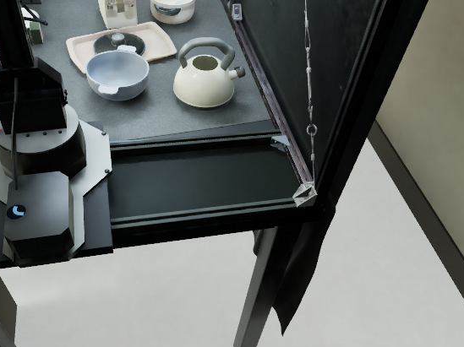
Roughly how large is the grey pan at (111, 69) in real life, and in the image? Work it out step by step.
Physical span ≈ 12.5 cm
Edges: (90, 85), (147, 63)
Span in the image = √((147 - 90)² + (85 - 63)²) = 61 px
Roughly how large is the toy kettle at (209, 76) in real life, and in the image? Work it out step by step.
Physical span ≈ 14.0 cm
Edges: (204, 110), (216, 38)
Span in the image = √((216 - 204)² + (110 - 38)²) = 73 px
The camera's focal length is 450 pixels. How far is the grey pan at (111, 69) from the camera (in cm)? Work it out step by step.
Distance from the camera = focal length · physical span / span in the image = 450 · 12.5 / 61 = 92.2 cm
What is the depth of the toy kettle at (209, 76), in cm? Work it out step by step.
Distance from the camera = focal length · physical span / span in the image = 450 · 14.0 / 73 = 86.3 cm
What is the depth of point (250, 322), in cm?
113.5
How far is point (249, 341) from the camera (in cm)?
124.0
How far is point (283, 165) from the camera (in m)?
0.828
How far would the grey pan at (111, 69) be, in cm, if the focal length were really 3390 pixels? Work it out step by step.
Distance from the camera = focal length · physical span / span in the image = 3390 · 12.5 / 61 = 694.7 cm
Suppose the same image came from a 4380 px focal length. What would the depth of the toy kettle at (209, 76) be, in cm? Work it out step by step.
Distance from the camera = focal length · physical span / span in the image = 4380 · 14.0 / 73 = 840.0 cm
